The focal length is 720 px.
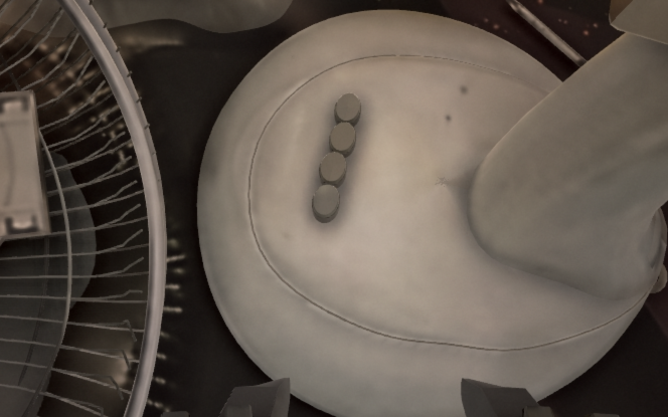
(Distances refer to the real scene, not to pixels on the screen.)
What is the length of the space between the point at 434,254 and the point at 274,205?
8.0 centimetres

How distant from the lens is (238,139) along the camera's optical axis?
1.192 feet

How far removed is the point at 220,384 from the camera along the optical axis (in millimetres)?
352

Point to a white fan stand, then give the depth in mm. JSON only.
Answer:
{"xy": [363, 247], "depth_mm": 337}

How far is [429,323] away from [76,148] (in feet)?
0.667

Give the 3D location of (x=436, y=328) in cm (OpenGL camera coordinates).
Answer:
(4.9, -5.7, -33.9)

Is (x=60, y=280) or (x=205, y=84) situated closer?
(x=60, y=280)

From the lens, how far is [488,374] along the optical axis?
1.133 ft

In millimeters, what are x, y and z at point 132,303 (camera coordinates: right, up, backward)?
(-101, -48, -357)

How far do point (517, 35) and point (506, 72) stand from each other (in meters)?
0.055

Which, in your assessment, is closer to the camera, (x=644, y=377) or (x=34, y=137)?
(x=34, y=137)

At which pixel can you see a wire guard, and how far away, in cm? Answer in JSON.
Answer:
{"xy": [31, 404], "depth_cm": 30.1}

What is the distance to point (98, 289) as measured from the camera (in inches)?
14.05

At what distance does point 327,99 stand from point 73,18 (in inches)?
4.89

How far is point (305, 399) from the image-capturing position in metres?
0.344

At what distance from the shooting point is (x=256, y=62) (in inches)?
15.99

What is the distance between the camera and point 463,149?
35.9 cm

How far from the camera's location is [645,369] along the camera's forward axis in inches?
15.16

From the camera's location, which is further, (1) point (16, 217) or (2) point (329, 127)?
(2) point (329, 127)
